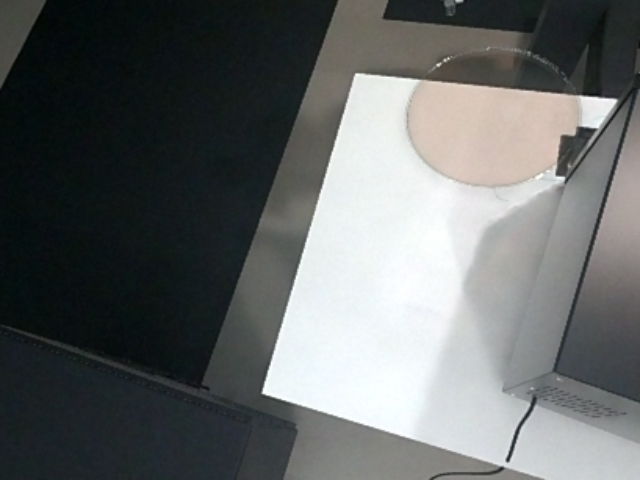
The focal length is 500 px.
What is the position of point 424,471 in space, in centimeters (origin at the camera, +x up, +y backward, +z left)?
(-75.2, -161.2, -33.0)

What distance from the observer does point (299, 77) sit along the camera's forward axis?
2241 millimetres

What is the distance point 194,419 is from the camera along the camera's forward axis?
1.068 m

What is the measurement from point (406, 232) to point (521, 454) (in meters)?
0.482

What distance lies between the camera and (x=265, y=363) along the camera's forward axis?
5.884 feet

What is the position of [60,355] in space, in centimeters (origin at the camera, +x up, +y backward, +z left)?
(-28.9, -115.8, 64.9)

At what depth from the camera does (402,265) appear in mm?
1090

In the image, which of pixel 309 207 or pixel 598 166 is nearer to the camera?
pixel 598 166

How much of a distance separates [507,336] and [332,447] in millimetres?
891

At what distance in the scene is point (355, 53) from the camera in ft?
7.404

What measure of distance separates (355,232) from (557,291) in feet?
1.442

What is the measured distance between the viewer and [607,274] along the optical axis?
0.712m

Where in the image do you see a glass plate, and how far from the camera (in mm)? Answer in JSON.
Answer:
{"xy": [453, 128], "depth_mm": 1192}

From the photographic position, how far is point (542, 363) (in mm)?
738

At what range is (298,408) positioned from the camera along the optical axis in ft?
5.650

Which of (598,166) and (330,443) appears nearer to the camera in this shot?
(598,166)

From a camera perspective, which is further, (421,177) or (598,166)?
(421,177)

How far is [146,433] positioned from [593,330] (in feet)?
2.940
